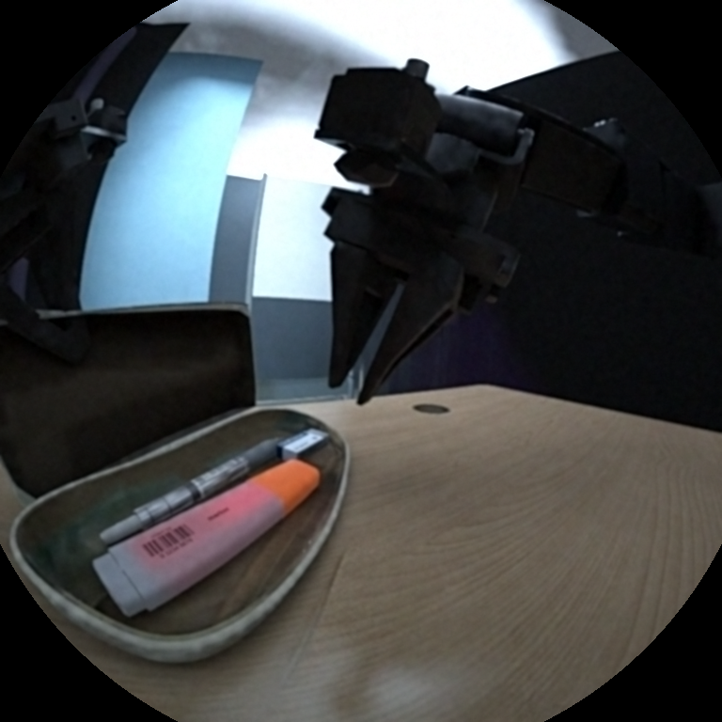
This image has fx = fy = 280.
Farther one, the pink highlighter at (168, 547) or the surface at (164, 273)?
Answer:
the surface at (164, 273)
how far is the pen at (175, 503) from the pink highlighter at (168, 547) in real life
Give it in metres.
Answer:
about 0.040 m
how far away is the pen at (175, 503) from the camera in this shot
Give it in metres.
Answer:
about 0.095 m
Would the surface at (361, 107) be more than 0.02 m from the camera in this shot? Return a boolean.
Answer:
true
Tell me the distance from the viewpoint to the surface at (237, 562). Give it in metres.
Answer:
about 0.080 m
